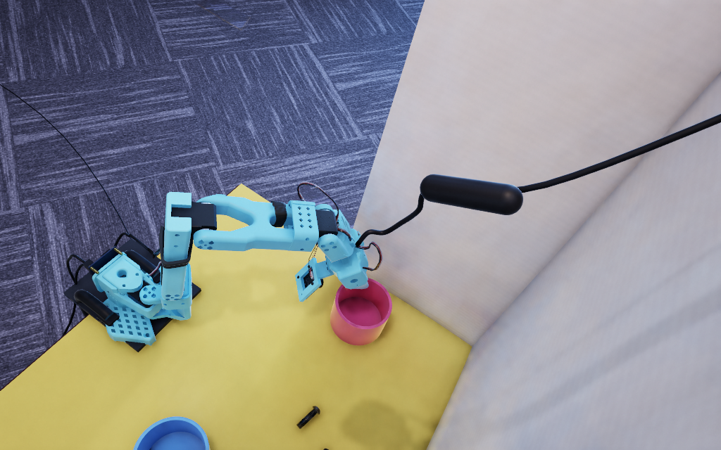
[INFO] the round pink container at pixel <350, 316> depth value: 75.5 centimetres.
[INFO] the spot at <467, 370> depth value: 70.5 centimetres.
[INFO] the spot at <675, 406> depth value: 20.1 centimetres.
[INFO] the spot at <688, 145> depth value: 35.0 centimetres.
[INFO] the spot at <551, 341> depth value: 40.7 centimetres.
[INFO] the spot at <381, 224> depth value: 69.4 centimetres.
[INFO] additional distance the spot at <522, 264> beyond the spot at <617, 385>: 33.8 centimetres.
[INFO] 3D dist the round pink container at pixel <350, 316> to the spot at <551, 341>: 38.8 centimetres.
